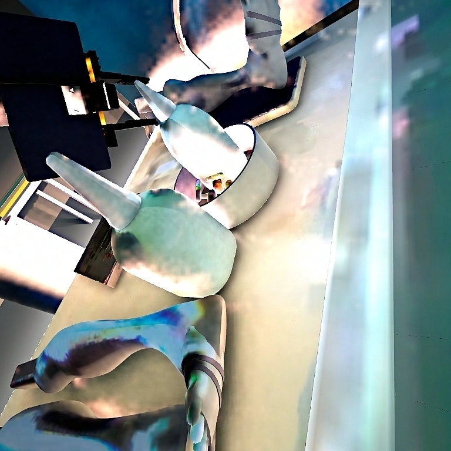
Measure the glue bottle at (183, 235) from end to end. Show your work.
True size ≈ 5.9 cm
Edges: (149, 282), (203, 209)
Size in the image = √((203 − 149)² + (282 − 209)²) = 91 px
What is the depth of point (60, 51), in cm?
26.6
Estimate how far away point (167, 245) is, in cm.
14.5
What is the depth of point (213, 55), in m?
0.322
